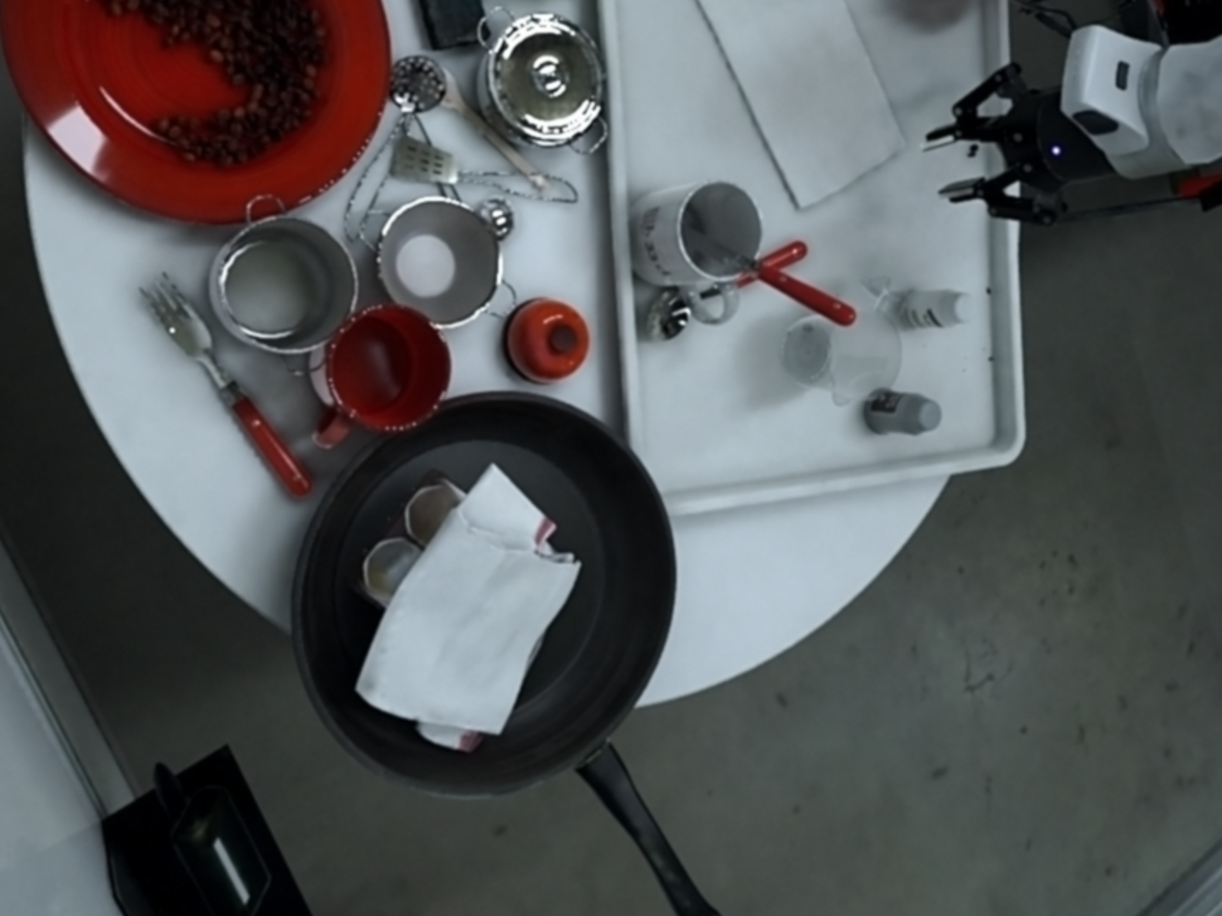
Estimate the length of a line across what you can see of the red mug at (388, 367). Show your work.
True span: about 10.6 cm
Edge pixels: (313, 384), (449, 354)
Span in the image = sqrt((449 - 313)^2 + (384 - 354)^2) = 139 px
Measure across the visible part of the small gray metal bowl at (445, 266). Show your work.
True span: about 9.9 cm
Edge pixels: (415, 199), (458, 325)
Span in the image = sqrt((458 - 415)^2 + (325 - 199)^2) = 133 px
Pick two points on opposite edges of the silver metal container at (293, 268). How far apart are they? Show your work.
True span: about 9.6 cm
Edge pixels: (249, 344), (320, 225)
Span in the image = sqrt((320 - 249)^2 + (344 - 225)^2) = 139 px
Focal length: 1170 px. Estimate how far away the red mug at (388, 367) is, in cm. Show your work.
Distance = focal length * true span / span in the image = 1170 * 10.6 / 139 = 89.2 cm
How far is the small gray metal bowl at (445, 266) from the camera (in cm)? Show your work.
Distance = focal length * true span / span in the image = 1170 * 9.9 / 133 = 87.1 cm
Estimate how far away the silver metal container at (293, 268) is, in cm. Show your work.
Distance = focal length * true span / span in the image = 1170 * 9.6 / 139 = 80.8 cm
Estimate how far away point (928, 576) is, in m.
2.110
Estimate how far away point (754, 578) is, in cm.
106.8
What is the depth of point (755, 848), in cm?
196.0
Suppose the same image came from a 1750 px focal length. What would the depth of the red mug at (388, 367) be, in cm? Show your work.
Distance = focal length * true span / span in the image = 1750 * 10.6 / 139 = 133.5 cm
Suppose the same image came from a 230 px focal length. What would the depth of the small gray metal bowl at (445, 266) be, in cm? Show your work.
Distance = focal length * true span / span in the image = 230 * 9.9 / 133 = 17.1 cm
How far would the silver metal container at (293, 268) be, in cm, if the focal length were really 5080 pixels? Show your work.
Distance = focal length * true span / span in the image = 5080 * 9.6 / 139 = 350.8 cm
